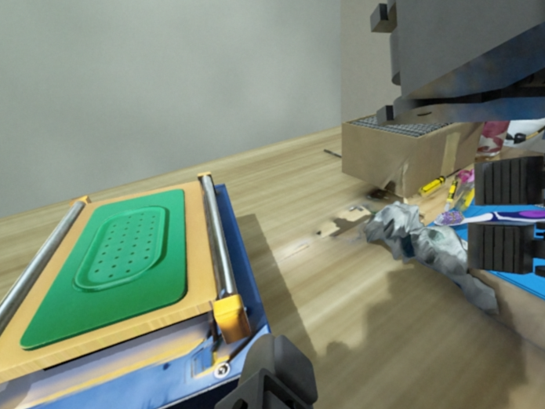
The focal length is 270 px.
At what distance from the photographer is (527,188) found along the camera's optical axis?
0.352ft

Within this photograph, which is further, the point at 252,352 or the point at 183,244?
the point at 183,244

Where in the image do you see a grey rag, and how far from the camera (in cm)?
(449, 246), 27.9 cm

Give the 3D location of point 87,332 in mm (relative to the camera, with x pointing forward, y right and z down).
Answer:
(155, -96, 69)

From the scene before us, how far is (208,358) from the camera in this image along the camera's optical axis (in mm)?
154

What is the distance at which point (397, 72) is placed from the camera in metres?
0.053

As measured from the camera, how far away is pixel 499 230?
0.107 m

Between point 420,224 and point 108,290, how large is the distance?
1.173ft

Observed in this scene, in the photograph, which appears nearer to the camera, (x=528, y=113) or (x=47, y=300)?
(x=528, y=113)

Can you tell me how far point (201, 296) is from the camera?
16.4 cm

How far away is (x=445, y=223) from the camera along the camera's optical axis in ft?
1.030

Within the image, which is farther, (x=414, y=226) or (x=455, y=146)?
(x=455, y=146)

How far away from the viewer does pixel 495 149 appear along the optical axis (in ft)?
1.732

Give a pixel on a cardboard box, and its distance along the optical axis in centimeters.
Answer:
(444,148), 43.8 centimeters

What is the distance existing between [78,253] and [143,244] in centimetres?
4.7

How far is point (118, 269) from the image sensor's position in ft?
0.641

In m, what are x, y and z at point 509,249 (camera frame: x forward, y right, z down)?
(0.105, 0.107, 0.020)

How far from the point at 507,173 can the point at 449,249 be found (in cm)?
19.5

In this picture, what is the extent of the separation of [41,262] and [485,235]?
11.34 inches
